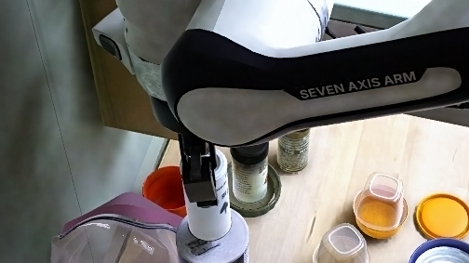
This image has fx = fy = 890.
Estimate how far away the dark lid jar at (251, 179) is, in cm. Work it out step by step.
True size: about 4.5 cm
Endpoints: (232, 179), (266, 179)
Size in pixels = 266 - 232 = 34 px
Distance from the camera = focal length * true size / size in pixels = 890 * 4.5 / 34 = 117.8 cm
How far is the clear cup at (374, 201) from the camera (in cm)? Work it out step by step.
True size: about 7.1 cm
Endpoints: (353, 201), (405, 201)
Size in pixels = 405 - 353 = 52 px
Distance from the camera = focal length * true size / size in pixels = 890 * 7.1 / 52 = 121.5 cm
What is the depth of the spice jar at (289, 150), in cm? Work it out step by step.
True size: about 4.4 cm
Endpoints: (277, 150), (308, 150)
Size in pixels = 308 - 277 = 31 px
Distance from the camera = focal length * true size / size in pixels = 890 * 4.4 / 31 = 126.3 cm
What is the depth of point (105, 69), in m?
0.98
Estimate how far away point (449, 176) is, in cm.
128.5
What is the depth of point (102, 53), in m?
0.96
